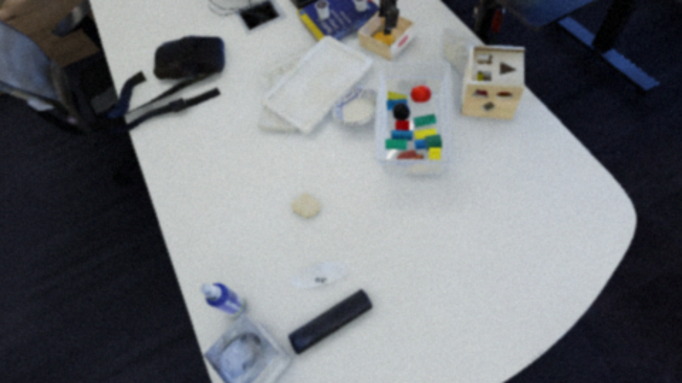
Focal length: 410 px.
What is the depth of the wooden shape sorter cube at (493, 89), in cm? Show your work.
Actual size ≈ 19.7 cm
Opposite edges: (491, 117), (497, 45)
Apparent size = √((497 − 491)² + (117 − 45)²) = 72 px
Distance = focal length × actual size / apparent size = 410 × 19.7 / 72 = 112.2 cm
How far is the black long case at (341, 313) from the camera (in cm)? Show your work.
Actual size ≈ 20.5 cm
Opposite edges: (292, 346), (369, 296)
Apparent size = √((369 − 292)² + (346 − 296)²) = 92 px
Distance = focal length × actual size / apparent size = 410 × 20.5 / 92 = 91.4 cm
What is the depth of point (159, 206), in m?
1.176
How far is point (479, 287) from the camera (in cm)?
93.4
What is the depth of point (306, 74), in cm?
130.2
